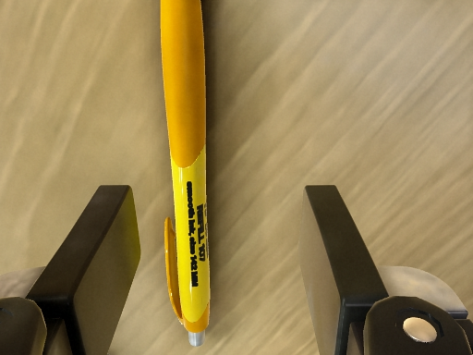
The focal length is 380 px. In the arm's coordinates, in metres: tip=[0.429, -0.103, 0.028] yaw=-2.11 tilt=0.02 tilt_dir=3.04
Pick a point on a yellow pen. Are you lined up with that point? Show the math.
Yellow pen: at (182, 134)
Spot straight below the gripper: (222, 167)
Error right in the picture: about -0.009 m
Error up in the picture: about 0.015 m
Picture right, in the arm's axes = (cos(yaw), sin(yaw)) = (cos(-2.11), sin(-2.11)) = (-0.513, -0.858)
Picture up, in the arm's axes = (-sin(yaw), cos(yaw)) = (0.858, -0.513)
Move = error right * picture right + error up * picture up = -0.009 * (-0.513, -0.858) + 0.015 * (0.858, -0.513) = (0.017, 0.000) m
Target = tip + move = (0.429, -0.103) + (0.017, 0.000) = (0.446, -0.103) m
Length of the move = sqrt(0.017^2 + 0.000^2) = 0.017 m
Lined up (within 0.02 m)? 0.017 < 0.02, so yes
